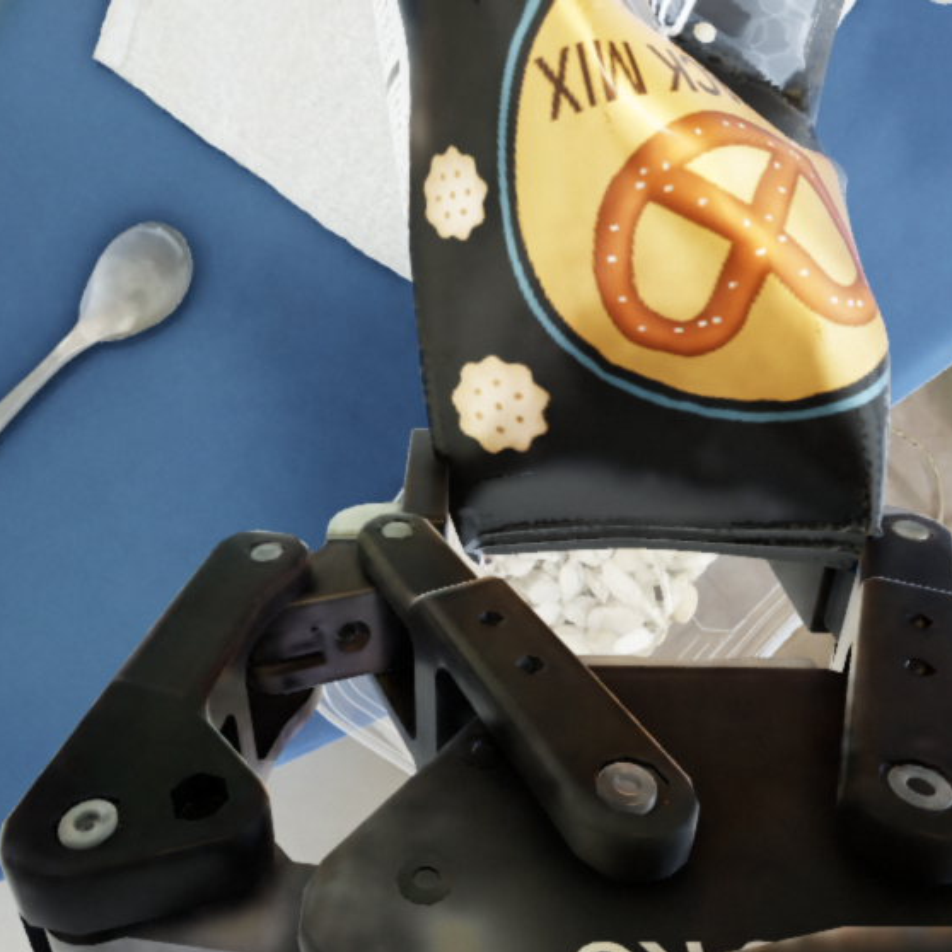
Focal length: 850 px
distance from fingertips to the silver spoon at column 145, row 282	235 millimetres.
